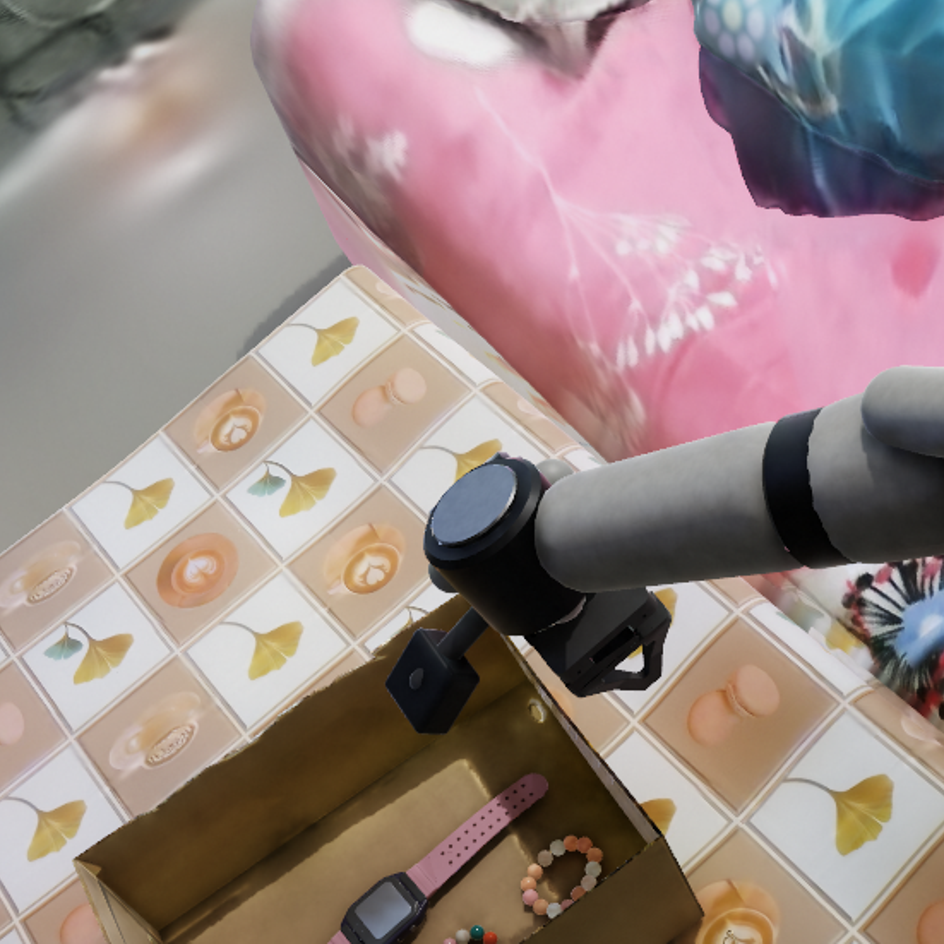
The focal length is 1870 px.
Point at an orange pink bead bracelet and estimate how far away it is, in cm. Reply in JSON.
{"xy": [528, 884], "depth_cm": 118.7}
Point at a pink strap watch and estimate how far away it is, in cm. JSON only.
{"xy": [410, 903], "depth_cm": 119.9}
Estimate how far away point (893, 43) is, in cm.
138.6
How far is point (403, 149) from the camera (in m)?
1.609
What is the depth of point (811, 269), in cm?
137.6
